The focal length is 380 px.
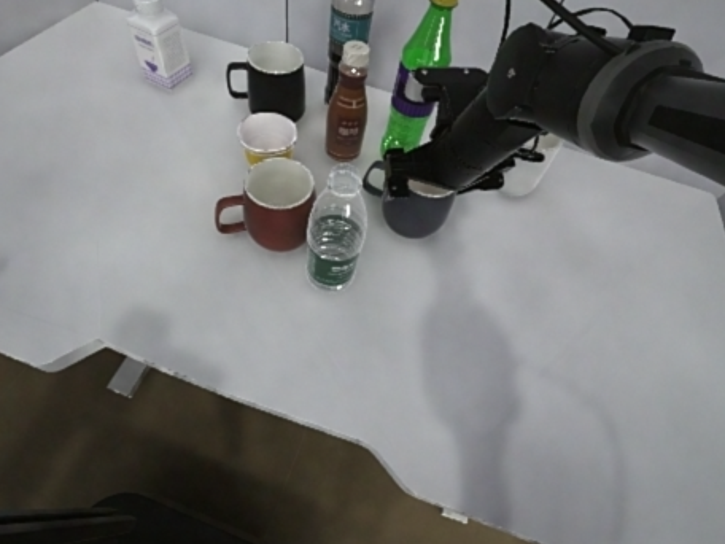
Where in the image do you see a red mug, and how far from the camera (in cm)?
(275, 209), 40.4 cm

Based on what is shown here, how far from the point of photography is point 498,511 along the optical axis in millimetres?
371

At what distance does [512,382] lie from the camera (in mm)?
440

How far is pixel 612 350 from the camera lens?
1.582ft

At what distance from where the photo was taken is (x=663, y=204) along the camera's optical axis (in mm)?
640

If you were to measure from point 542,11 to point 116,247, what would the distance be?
25.48 inches

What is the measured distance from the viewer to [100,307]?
0.407 m

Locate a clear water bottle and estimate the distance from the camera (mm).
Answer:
[333, 220], 346 mm

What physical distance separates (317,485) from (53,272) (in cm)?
84.8

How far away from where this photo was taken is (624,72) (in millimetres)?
181

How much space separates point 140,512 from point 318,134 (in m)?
0.822

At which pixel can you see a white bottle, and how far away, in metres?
(159,26), 0.529 metres

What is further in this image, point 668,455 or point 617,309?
point 617,309

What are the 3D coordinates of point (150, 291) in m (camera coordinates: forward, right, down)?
(0.425, -0.245, 0.023)

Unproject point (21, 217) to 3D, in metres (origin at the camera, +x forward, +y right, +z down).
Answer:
(0.447, -0.421, -0.068)

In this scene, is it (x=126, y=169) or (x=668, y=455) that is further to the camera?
(x=126, y=169)

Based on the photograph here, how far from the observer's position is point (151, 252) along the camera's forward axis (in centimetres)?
45.1

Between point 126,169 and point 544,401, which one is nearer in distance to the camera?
point 544,401

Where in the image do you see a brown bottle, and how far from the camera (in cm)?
(337,120), 50.9 cm

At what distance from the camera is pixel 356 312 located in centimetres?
45.3

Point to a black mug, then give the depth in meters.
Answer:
[280, 83], 0.536 meters

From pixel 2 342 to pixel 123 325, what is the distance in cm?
11.3
